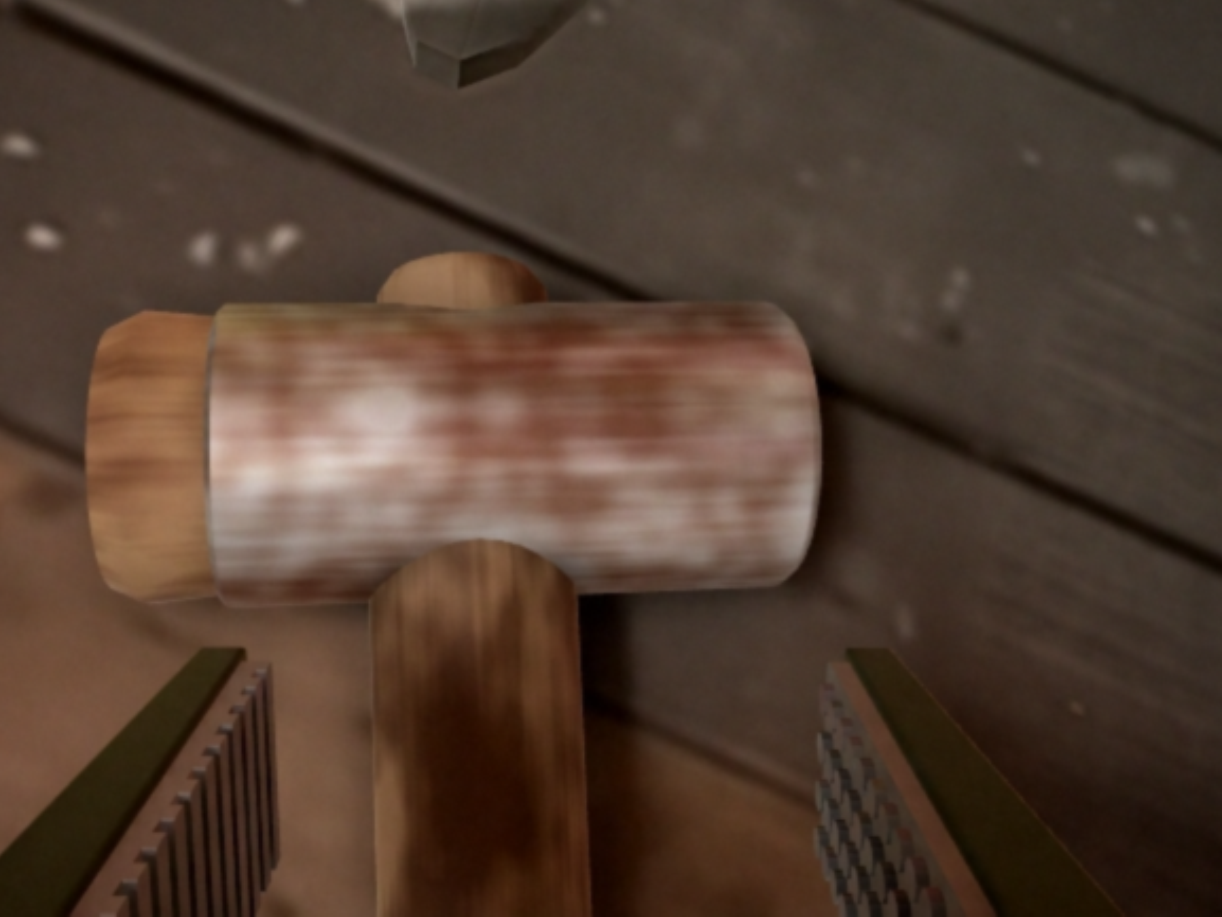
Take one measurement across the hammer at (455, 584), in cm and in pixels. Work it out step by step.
Physical size ≈ 10.2 cm
Endpoints: (105, 584), (781, 584)
Apparent size = 781 - 105 = 676 px
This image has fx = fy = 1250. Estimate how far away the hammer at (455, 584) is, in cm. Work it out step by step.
Distance from the camera = focal length * physical size / apparent size = 1250 * 10.2 / 676 = 18.9 cm
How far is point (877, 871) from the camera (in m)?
0.102
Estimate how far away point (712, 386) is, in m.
0.184
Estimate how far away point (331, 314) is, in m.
0.187
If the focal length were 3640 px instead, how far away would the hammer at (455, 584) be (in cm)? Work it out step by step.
Distance from the camera = focal length * physical size / apparent size = 3640 * 10.2 / 676 = 54.9 cm
